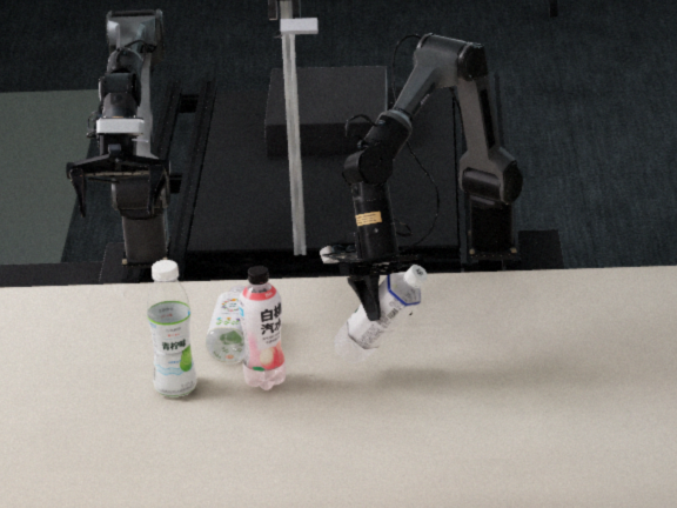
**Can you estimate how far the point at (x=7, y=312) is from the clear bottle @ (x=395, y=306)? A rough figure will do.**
0.7 metres

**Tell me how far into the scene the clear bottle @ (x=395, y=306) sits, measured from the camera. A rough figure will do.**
3.3 metres

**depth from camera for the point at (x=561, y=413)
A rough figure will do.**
3.3 metres

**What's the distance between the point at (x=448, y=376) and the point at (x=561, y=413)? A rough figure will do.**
0.2 metres

